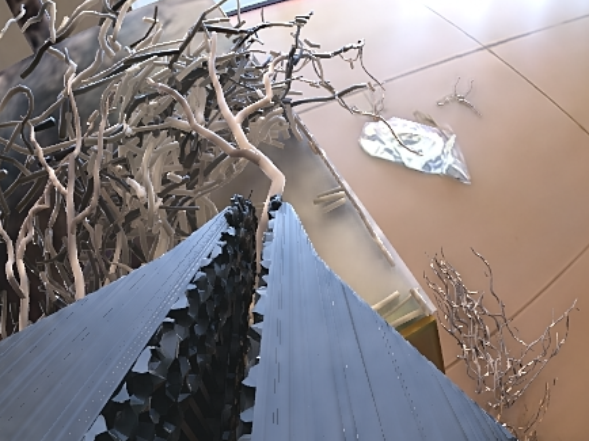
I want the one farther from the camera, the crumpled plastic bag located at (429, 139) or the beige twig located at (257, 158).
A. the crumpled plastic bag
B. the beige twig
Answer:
A. the crumpled plastic bag
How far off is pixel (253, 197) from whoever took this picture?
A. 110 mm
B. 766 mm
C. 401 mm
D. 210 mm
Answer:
D. 210 mm
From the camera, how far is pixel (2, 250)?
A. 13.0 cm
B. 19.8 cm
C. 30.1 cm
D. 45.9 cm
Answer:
B. 19.8 cm
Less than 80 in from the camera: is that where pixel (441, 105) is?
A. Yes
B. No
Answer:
A. Yes
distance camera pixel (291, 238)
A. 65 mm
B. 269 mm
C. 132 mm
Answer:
A. 65 mm
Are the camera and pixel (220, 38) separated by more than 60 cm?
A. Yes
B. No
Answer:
B. No
